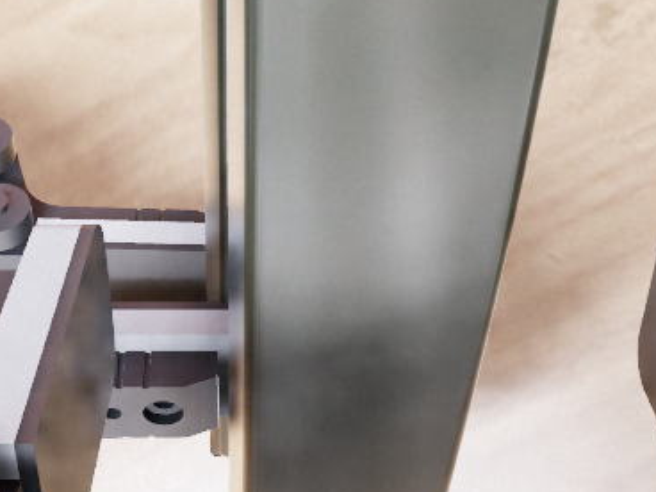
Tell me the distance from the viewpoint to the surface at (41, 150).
32.2 cm

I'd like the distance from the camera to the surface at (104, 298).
12.0 cm

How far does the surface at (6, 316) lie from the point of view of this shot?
10.1 cm

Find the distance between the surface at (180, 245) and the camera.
18.0 cm

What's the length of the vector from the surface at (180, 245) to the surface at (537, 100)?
8.5 cm

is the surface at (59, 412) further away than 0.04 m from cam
Yes

